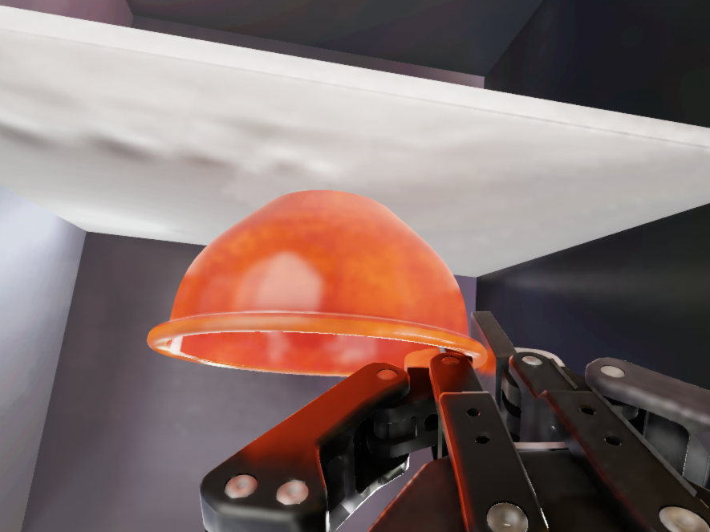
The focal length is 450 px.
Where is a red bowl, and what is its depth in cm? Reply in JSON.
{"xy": [260, 293], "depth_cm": 11.1}
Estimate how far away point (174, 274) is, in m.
0.322
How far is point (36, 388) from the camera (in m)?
0.280
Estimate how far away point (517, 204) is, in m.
0.178
